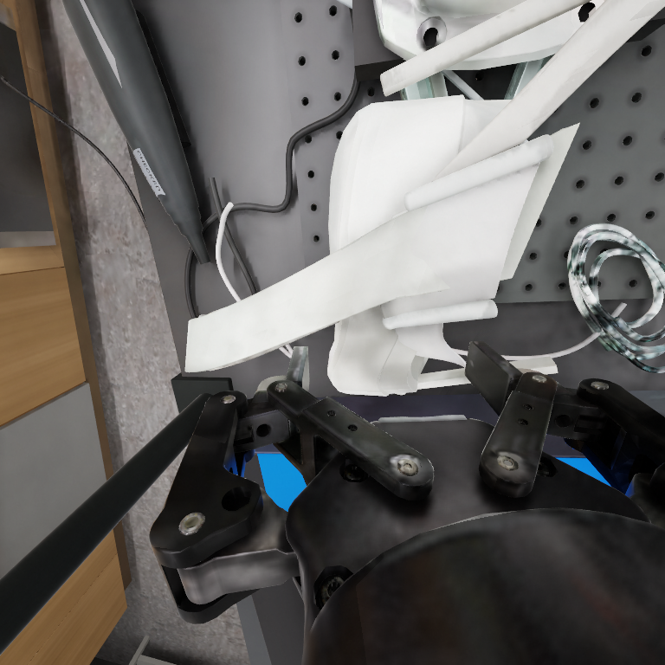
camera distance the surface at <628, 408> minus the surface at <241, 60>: -0.14m.
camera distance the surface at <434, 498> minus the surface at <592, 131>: -0.14m.
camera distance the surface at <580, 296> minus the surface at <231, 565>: 0.17m.
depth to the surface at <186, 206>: 0.26m.
